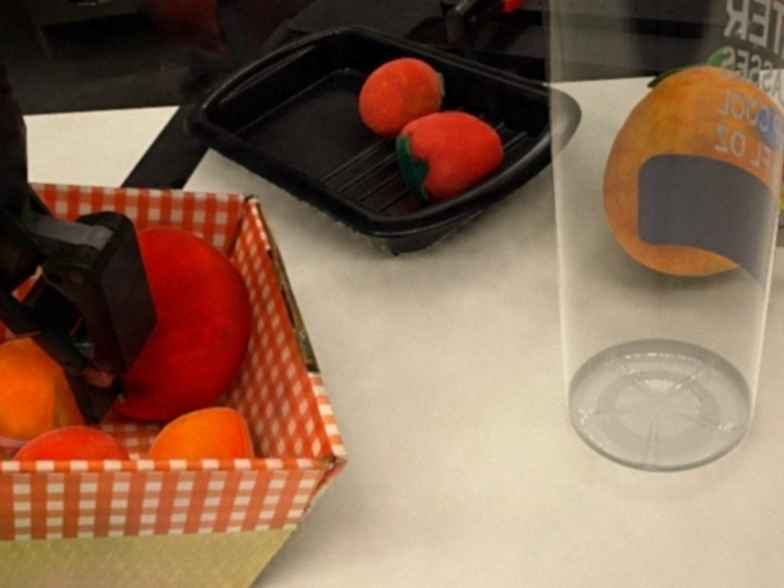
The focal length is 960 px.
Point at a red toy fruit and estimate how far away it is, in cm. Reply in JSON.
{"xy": [398, 82], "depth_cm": 56.5}
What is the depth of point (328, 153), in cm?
62.0
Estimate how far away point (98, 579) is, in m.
0.360
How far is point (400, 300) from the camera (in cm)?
50.2
